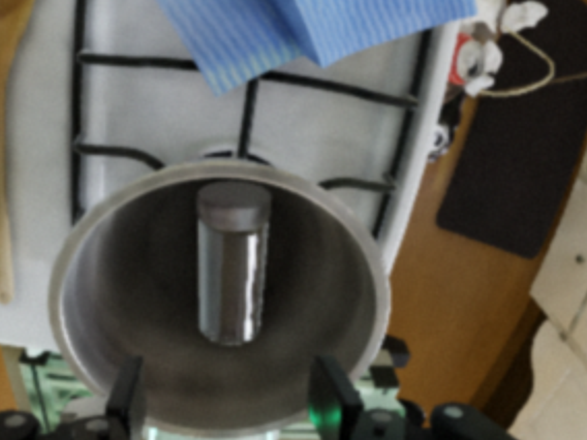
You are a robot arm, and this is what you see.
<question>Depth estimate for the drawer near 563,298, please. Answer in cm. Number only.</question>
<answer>145.3</answer>
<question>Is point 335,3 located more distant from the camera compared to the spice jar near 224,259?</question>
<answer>no</answer>
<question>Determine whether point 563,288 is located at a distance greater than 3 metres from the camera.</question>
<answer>no</answer>
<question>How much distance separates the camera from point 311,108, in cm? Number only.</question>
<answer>32.7</answer>
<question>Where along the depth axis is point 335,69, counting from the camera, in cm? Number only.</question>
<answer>31.7</answer>
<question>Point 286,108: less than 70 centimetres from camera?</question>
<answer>yes</answer>
